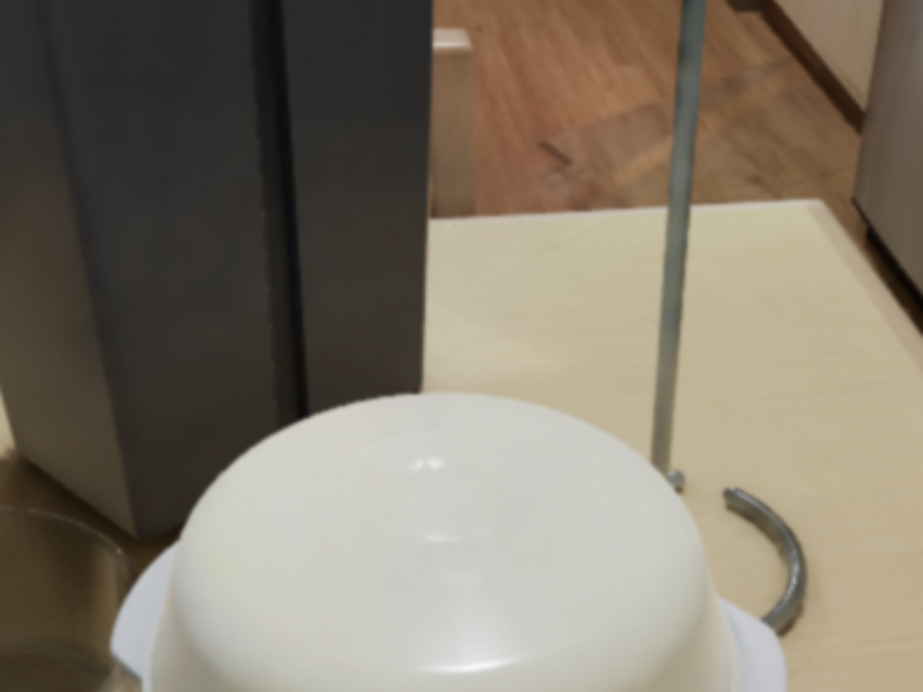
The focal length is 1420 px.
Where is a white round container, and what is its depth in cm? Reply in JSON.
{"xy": [395, 611], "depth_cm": 41.6}
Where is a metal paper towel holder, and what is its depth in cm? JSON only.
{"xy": [688, 99], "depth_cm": 50.4}
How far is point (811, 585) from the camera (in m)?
0.64
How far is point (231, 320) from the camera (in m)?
0.65
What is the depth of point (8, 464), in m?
0.72
